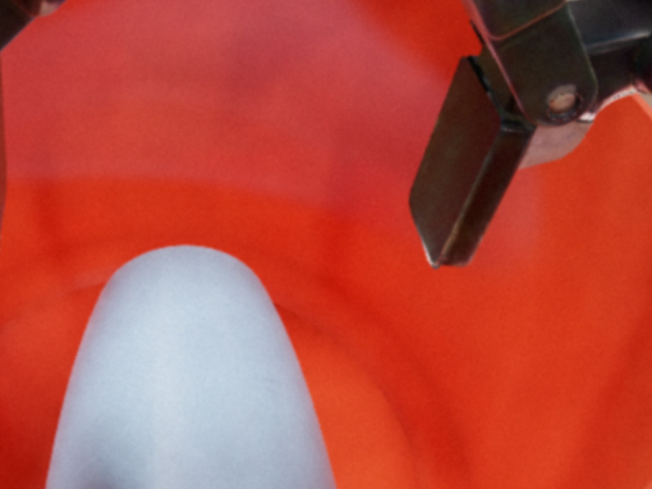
Tell me the distance between point [444, 434] and point [145, 351].
[1] 49.0 cm
[2] 23.6 cm
[3] 11.4 cm
[4] 5.5 cm
3
Tell me the distance between point [220, 292] and point [477, 460].
[1] 19.5 cm
[2] 9.4 cm
[3] 4.6 cm
2
Tell me the distance between point [324, 294] and point [337, 63].
[1] 9.8 cm
[2] 14.1 cm
[3] 20.3 cm
1
Work out how far point [477, 460] is from the camera's viewpoint.
[1] 25.5 cm
[2] 8.5 cm
[3] 14.7 cm
[4] 4.9 cm
1
